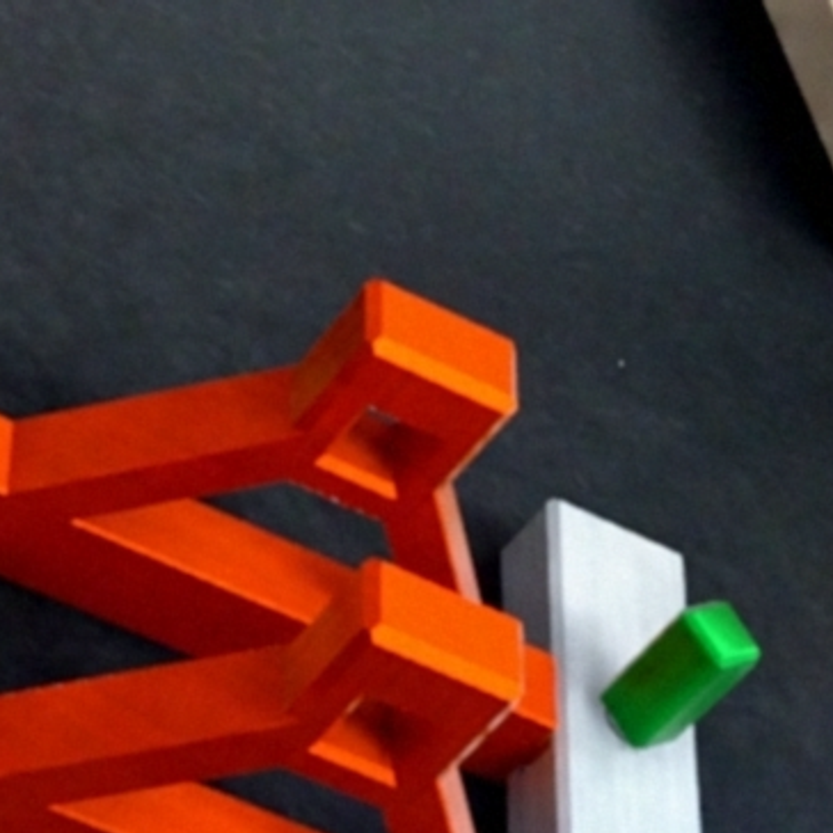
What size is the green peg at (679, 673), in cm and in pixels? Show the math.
Physical size ≈ 1.8 cm
Edges: (615, 735), (736, 619)
Size in pixels = √((736 − 615)² + (735 − 619)²) = 168 px
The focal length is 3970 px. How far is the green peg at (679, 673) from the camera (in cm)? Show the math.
Depth = focal length × physical size / size in pixels = 3970 × 1.8 / 168 = 42.5 cm
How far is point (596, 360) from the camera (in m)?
0.475
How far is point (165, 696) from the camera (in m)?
0.363
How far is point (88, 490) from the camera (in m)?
0.388
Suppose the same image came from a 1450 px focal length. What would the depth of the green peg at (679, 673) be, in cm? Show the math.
Depth = focal length × physical size / size in pixels = 1450 × 1.8 / 168 = 15.5 cm
